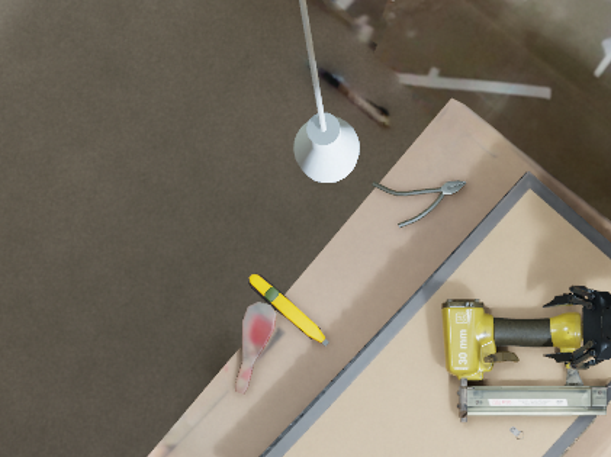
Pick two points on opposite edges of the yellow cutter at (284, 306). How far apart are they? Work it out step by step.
Actual size ≈ 14.5 cm
Opposite edges: (251, 277), (327, 344)
Apparent size = √((327 − 251)² + (344 − 277)²) = 101 px
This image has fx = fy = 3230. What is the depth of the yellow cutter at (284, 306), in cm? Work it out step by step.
Distance = focal length × actual size ÷ apparent size = 3230 × 14.5 ÷ 101 = 463.7 cm
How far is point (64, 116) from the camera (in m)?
5.624
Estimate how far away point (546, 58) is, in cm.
560.4
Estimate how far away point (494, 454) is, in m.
4.478
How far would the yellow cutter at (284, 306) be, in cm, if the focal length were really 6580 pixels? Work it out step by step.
Distance = focal length × actual size ÷ apparent size = 6580 × 14.5 ÷ 101 = 944.7 cm
